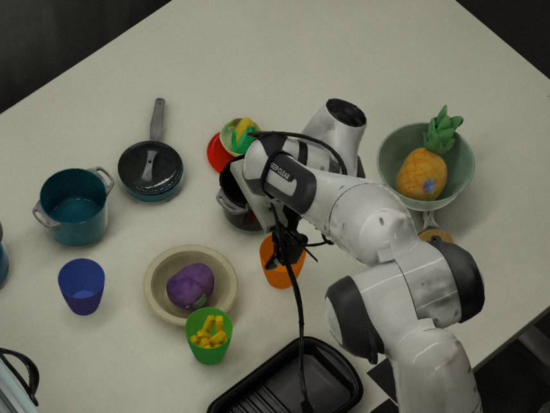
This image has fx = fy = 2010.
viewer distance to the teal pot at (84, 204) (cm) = 347
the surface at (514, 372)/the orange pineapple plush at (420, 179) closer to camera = orange pineapple plush at (420, 179)
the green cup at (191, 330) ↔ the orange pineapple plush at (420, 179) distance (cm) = 47
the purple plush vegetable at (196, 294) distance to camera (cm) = 331
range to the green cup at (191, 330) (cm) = 328
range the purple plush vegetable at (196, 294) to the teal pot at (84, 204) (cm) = 29
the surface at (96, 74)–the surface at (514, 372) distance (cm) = 116
